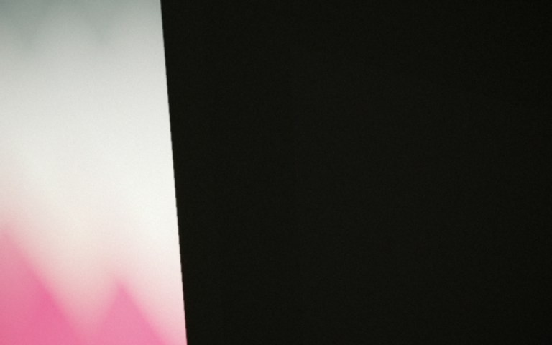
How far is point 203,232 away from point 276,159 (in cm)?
28.1

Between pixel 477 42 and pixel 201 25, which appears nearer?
pixel 477 42

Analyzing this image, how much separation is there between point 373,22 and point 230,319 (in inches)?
30.54

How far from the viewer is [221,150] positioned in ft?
11.719

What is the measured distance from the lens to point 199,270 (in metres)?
3.738

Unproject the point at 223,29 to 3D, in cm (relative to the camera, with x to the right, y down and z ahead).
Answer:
(-9.2, -25.2, 345.2)

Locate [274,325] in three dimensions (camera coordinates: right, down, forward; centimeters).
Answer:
(-0.2, 28.5, 365.5)

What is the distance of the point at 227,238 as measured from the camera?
11.980 feet

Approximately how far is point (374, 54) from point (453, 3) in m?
0.204

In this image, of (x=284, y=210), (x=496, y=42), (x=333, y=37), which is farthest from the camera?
(x=284, y=210)

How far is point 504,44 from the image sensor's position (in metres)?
3.059

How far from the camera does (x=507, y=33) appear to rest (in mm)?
3048

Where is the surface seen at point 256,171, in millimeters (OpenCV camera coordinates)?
(-36, -2, 3533)

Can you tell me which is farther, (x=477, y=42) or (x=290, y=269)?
(x=290, y=269)

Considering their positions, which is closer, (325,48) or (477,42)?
(477,42)

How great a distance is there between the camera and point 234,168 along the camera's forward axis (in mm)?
3567

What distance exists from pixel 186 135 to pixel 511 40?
0.793 meters

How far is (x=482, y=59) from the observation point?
3098mm

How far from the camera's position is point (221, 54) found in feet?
11.419

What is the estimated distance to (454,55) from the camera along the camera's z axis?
3133mm

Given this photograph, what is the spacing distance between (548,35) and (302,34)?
1.640ft

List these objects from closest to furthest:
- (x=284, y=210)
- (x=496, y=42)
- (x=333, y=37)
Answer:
1. (x=496, y=42)
2. (x=333, y=37)
3. (x=284, y=210)

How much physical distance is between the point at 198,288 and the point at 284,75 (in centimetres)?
55.8
